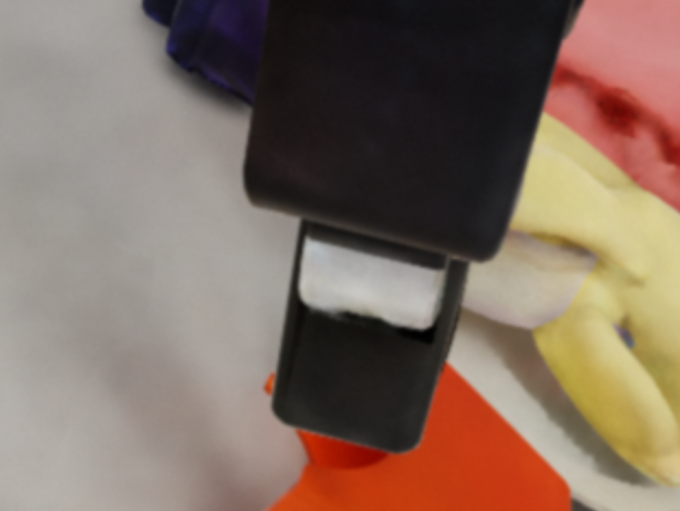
Operator: For this photo, is the spot at pixel [167, 378] or the yellow plush banana at [595, 246] closer to the camera?
Robot: the spot at pixel [167, 378]
Operator: How far is the spot at pixel [389, 47] from where the picture was taken? Roughly is fine.
Robot: 10 cm
Operator: Along the viewing direction, how far away is the spot at pixel [64, 305]? Roughly is fine.
Robot: 25 cm
Operator: Which of the two, the spot at pixel [51, 58] or the spot at pixel [23, 211], is further from the camera?
Robot: the spot at pixel [51, 58]
Operator: what depth is the spot at pixel [363, 402] at
Roughly is fine.
Robot: 15 cm
Operator: How much distance separates the camera from the spot at pixel [152, 152]? Roughly is fine.
Robot: 31 cm
Operator: how far is the spot at pixel [389, 47] from the yellow plush banana at [595, 246] in real life
Roughly is fine.
Robot: 19 cm
